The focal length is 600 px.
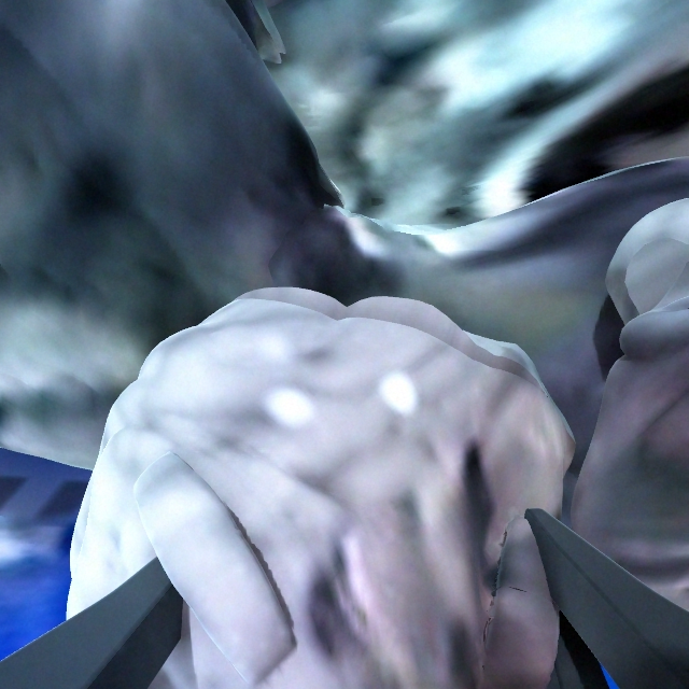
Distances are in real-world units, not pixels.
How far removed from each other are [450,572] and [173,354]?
2.29 inches

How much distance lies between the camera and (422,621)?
3.50 inches

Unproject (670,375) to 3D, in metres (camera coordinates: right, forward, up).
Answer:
(0.051, 0.094, -0.005)

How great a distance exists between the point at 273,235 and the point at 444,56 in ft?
0.243

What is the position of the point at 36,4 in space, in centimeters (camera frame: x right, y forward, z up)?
(-4.9, 9.5, 5.4)

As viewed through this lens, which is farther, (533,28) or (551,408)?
(533,28)

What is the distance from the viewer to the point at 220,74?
0.406 ft

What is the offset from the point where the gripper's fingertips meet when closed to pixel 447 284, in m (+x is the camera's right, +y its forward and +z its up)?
(0.019, 0.032, 0.050)

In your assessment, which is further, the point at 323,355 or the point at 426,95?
the point at 426,95

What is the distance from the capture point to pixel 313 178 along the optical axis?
6.04 inches

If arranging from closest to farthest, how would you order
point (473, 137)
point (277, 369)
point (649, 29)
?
point (277, 369) → point (649, 29) → point (473, 137)

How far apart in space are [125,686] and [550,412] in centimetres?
8.5

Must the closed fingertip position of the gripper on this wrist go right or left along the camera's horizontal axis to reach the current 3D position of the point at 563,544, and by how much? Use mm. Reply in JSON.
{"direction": "right", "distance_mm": 27}

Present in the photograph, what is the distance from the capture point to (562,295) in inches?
5.53

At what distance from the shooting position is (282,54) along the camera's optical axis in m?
0.182

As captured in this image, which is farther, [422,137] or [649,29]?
[422,137]

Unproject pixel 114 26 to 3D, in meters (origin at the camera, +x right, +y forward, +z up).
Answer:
(-0.040, 0.104, 0.055)

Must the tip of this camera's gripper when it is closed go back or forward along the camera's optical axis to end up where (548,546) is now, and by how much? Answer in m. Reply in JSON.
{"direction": "back", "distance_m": 0.018}

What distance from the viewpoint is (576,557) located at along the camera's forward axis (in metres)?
0.086

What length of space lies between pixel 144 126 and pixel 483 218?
9.6 centimetres

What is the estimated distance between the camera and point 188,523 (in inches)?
2.96

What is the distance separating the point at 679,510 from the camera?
96 mm

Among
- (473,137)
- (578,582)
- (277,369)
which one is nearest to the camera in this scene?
(578,582)

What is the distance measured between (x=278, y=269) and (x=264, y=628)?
87 millimetres

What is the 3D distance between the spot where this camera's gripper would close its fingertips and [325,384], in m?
0.032

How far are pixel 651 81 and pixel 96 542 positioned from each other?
15.9cm

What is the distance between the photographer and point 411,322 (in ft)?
0.406
